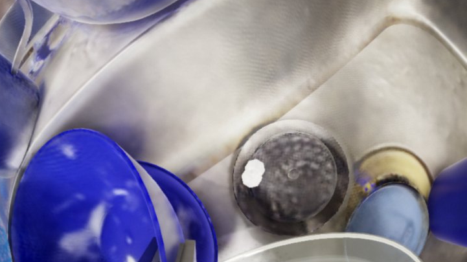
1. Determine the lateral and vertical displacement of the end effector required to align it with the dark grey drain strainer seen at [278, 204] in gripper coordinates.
Move the gripper 5.6 cm to the right and 1.0 cm down.
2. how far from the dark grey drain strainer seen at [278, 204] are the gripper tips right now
Distance is 8.3 cm.
